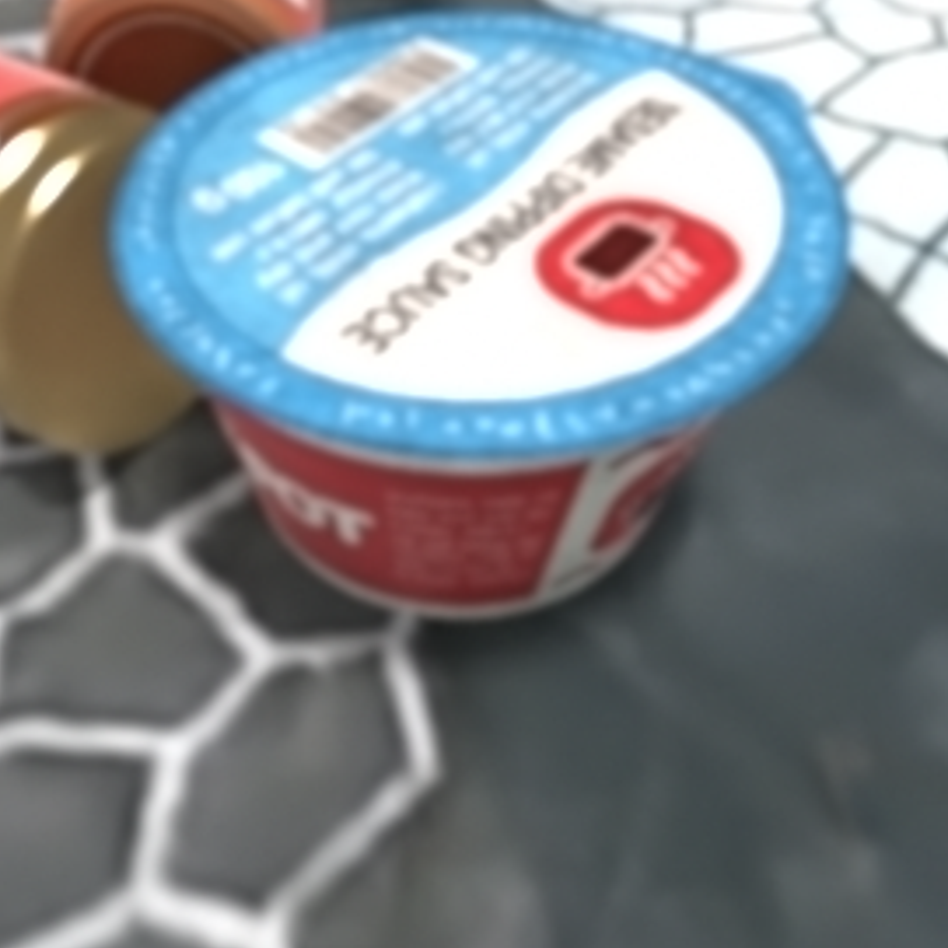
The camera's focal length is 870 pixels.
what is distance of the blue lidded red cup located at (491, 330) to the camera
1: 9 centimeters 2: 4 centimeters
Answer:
1
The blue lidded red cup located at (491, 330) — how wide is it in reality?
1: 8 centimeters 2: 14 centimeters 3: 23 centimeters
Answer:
1
